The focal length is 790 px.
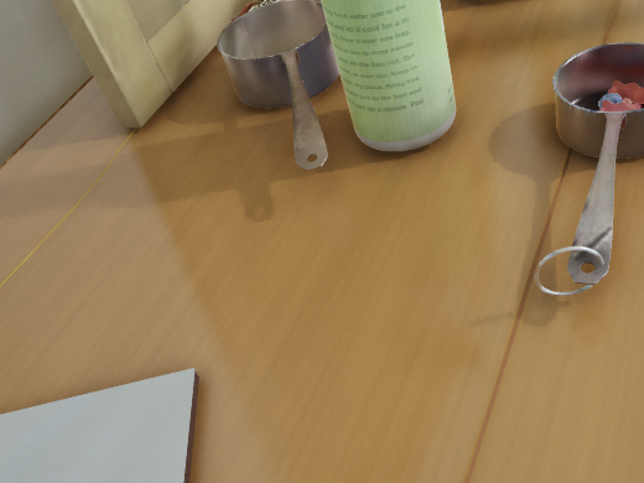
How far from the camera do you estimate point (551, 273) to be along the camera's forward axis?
385 millimetres

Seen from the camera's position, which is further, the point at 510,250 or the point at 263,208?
the point at 263,208

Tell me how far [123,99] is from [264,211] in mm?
163

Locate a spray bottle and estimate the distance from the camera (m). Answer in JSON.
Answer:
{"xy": [394, 24], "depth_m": 0.428}

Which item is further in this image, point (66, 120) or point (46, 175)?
point (66, 120)

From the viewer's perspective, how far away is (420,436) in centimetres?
33.5

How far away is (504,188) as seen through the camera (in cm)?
44.0

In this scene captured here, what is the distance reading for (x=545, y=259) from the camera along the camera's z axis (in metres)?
0.35

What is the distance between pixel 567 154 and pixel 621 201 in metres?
0.05

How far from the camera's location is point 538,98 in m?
0.50

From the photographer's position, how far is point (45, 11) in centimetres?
67.8

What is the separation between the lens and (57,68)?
27.41 inches

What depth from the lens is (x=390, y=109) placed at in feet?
1.52

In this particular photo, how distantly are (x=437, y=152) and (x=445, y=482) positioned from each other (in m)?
0.22

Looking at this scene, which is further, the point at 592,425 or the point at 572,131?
the point at 572,131

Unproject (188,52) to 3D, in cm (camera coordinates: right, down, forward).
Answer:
(-10.4, -14.8, 62.5)

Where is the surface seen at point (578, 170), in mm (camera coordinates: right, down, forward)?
(144, -40, 436)

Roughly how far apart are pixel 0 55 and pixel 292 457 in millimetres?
457
